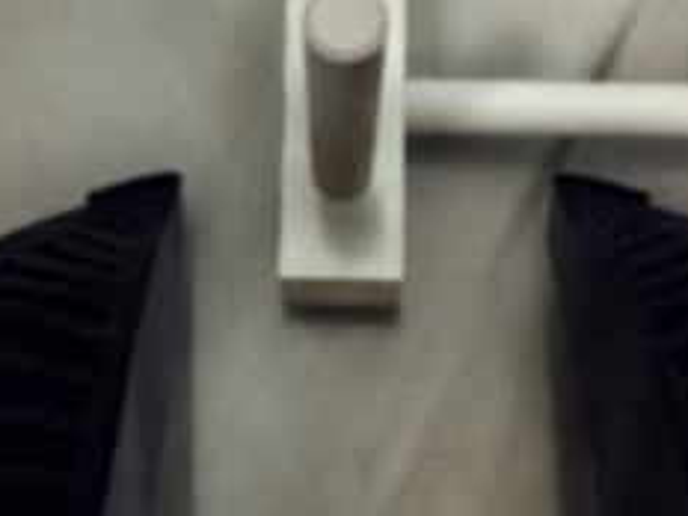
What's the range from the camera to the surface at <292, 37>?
0.169 m
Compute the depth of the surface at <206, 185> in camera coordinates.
0.183 m
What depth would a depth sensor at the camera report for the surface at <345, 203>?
0.165 m
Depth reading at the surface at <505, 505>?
0.176 m
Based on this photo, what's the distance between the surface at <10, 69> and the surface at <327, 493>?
0.068 m
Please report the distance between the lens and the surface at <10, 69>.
0.186 m
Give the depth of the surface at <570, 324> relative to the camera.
0.159 m
